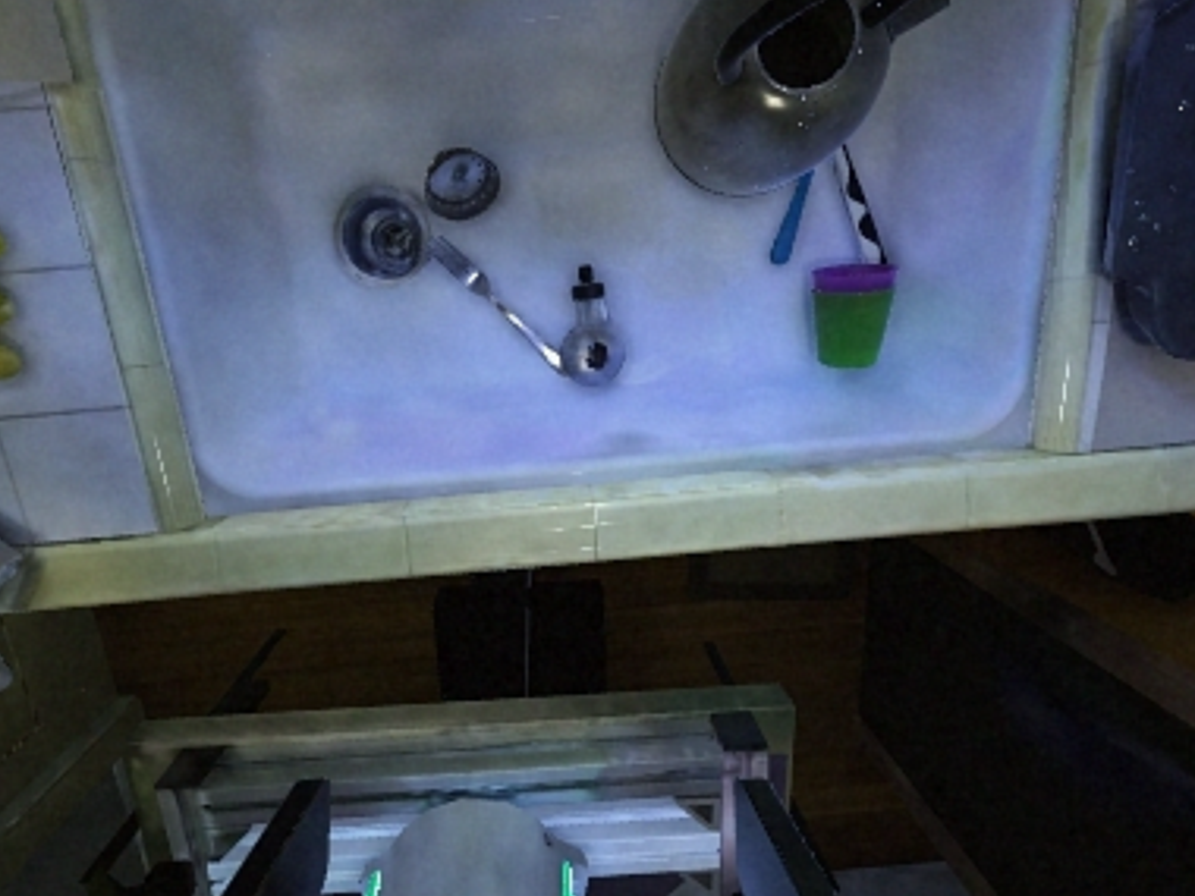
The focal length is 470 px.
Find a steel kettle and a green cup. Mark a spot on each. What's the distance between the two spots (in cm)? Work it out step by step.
Steel kettle: at (809, 67), depth ≈ 47.0 cm
Green cup: at (847, 337), depth ≈ 48.1 cm
Gap across the image ≈ 27.5 cm
Depth gap = 48.1 - 47.0 = 1.1 cm
Total distance = sqrt(gap across the image^2 + depth gap^2) = sqrt(27.5^2 + 1.1^2) = 27.5 cm
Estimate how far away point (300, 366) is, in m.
0.534
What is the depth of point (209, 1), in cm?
41.4
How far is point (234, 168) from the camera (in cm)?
45.7
